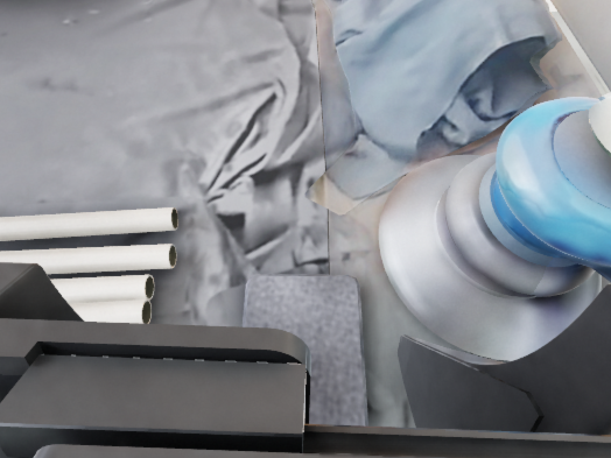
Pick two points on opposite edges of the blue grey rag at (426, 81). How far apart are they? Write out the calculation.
True span: about 12.8 cm
Opposite edges: (345, 74), (544, 92)
Span in pixels = sqrt((544 - 345)^2 + (92 - 74)^2) = 200 px
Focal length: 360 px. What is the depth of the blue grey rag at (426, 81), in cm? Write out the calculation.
Depth = focal length * true span / span in pixels = 360 * 12.8 / 200 = 23.0 cm
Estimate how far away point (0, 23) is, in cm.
28.5
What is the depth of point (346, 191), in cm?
22.3
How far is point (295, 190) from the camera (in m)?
0.22
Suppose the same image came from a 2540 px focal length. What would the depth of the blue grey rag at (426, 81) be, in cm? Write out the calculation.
Depth = focal length * true span / span in pixels = 2540 * 12.8 / 200 = 162.6 cm
